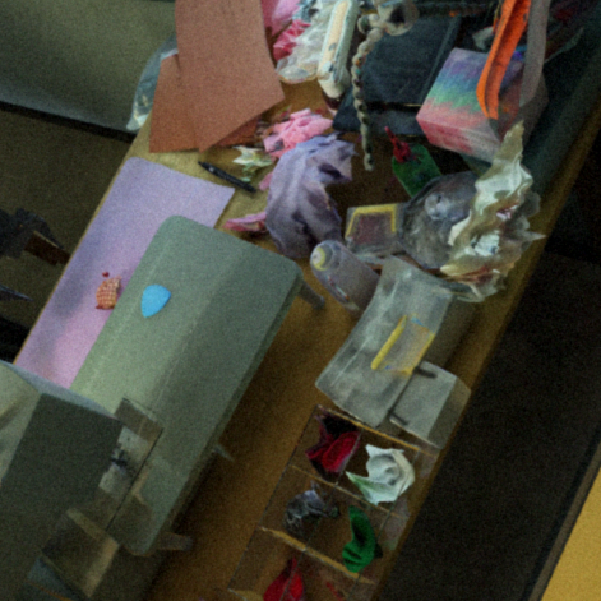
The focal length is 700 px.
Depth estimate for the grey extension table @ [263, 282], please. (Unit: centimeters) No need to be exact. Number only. 86
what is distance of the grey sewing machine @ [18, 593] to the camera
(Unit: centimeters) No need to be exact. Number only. 76
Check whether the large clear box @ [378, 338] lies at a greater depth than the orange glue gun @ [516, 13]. Yes
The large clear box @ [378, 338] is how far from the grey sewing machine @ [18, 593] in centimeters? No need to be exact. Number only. 48
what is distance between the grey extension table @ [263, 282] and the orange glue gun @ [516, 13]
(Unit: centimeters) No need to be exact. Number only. 40
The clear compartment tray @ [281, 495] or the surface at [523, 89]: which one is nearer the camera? surface at [523, 89]
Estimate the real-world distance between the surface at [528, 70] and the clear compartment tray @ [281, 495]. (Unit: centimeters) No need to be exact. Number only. 52
